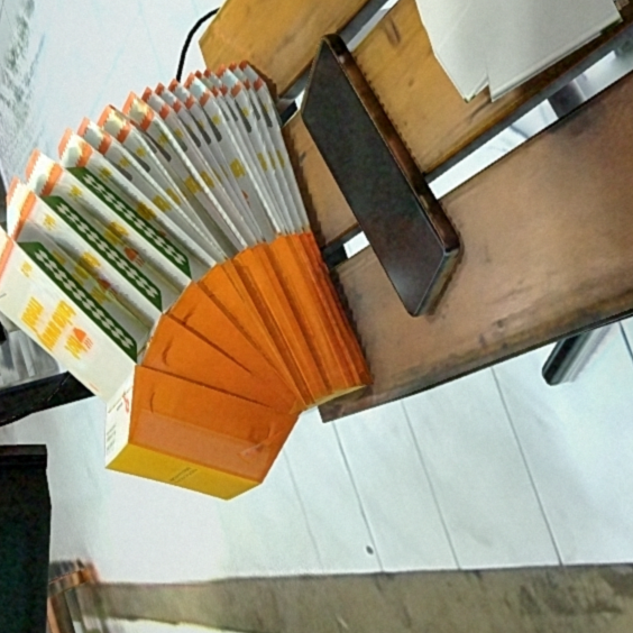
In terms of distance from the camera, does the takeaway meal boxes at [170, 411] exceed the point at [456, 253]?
Yes
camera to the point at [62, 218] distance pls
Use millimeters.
Its depth is about 783 mm.
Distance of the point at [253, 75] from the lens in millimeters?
The camera is 859 mm from the point at [253, 75].
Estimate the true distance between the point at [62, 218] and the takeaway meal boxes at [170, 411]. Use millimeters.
Close to 140 mm.
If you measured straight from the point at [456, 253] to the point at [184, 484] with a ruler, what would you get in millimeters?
That's roughly 289 mm.
